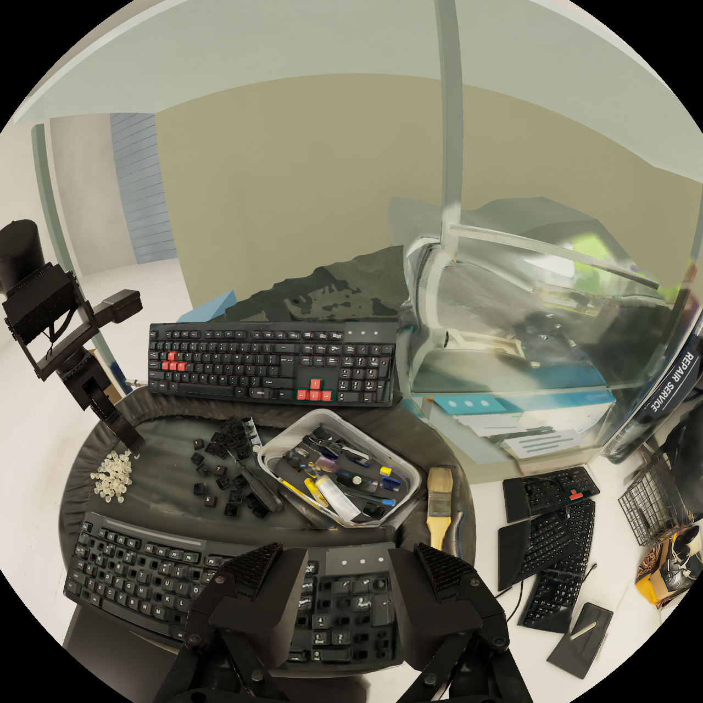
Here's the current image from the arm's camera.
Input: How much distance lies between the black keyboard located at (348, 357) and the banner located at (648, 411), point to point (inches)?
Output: Just about 31.9 inches.
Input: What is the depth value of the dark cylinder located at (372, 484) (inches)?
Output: Roughly 12.6 inches.
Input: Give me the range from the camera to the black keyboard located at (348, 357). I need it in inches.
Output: I'd say 16.5 inches.
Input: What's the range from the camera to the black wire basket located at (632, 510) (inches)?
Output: Roughly 18.2 inches.
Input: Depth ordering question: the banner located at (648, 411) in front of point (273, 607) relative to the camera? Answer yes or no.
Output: no
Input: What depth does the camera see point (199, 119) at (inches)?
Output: 21.8 inches from the camera.
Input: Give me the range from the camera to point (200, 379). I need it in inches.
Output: It's roughly 16.8 inches from the lens.
